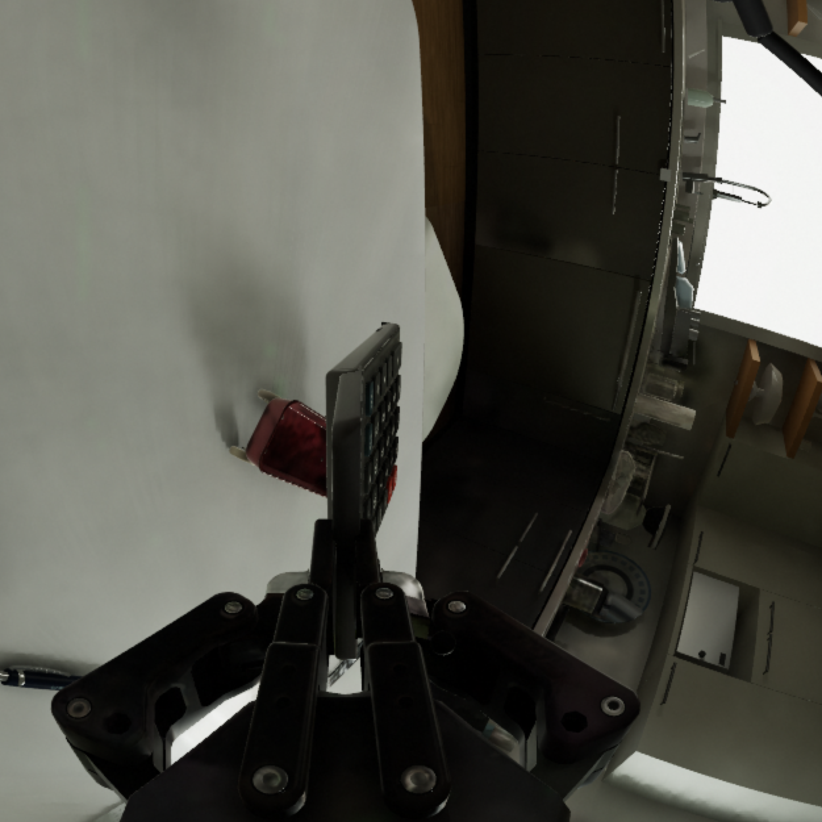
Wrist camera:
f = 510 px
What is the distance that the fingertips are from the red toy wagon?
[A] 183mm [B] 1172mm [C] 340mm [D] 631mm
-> A
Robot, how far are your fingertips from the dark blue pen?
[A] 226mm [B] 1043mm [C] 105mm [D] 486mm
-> A
